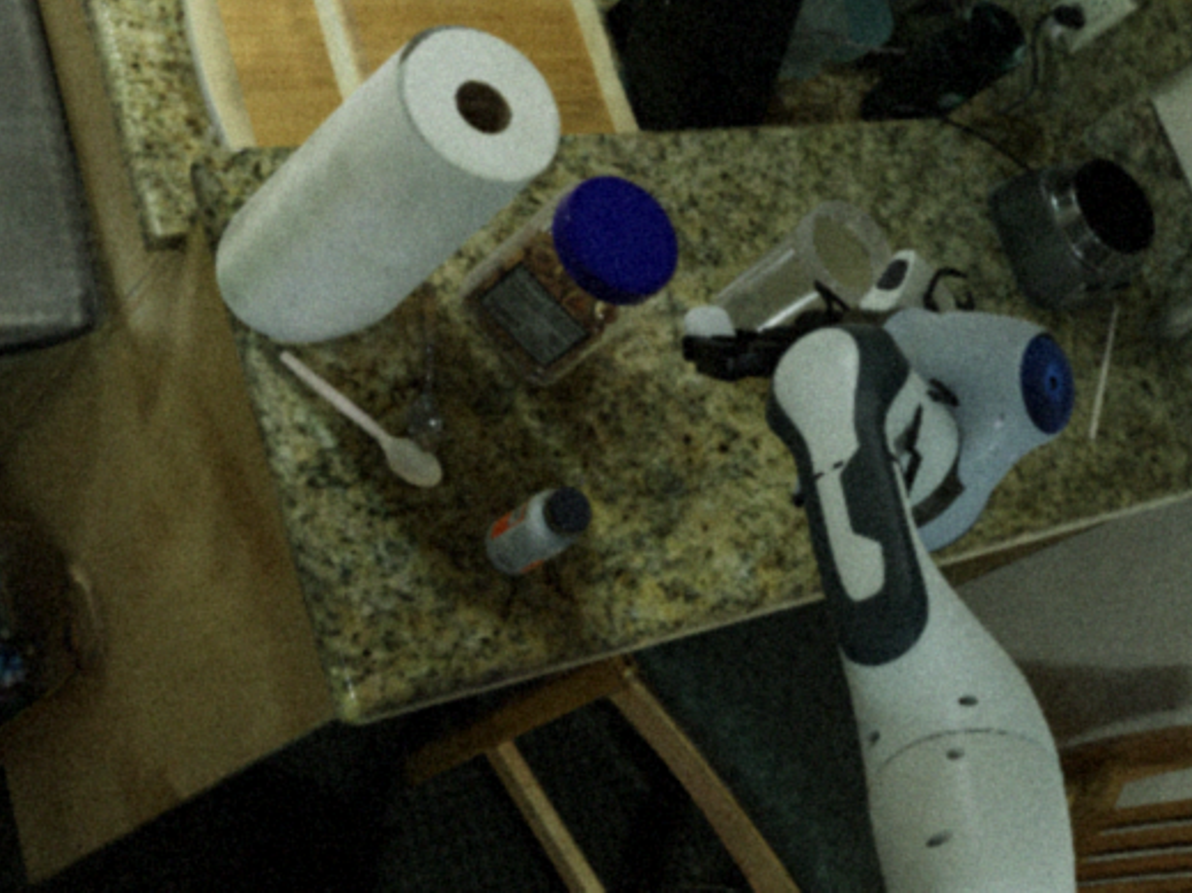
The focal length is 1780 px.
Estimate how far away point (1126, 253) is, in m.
2.010
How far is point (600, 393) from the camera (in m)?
1.656
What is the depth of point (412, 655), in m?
1.434
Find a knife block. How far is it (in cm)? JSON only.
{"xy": [671, 49], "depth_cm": 191.3}
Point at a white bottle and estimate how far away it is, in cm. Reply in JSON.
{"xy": [515, 533], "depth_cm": 147.4}
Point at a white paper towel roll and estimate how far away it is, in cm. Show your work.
Location: (437, 152)
Edge pixels: (320, 126), (450, 255)
Size in the image = sqrt((450 - 320)**2 + (255 - 126)**2) = 183 px
Physical size ~ 14.4 cm
Depth = focal length * physical size / size in the image = 1780 * 14.4 / 183 = 140.1 cm
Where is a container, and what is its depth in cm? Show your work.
Location: (547, 308)
Edge pixels: (514, 234), (603, 341)
Size in the image = sqrt((603 - 514)**2 + (341 - 234)**2) = 139 px
Physical size ~ 12.0 cm
Depth = focal length * physical size / size in the image = 1780 * 12.0 / 139 = 153.7 cm
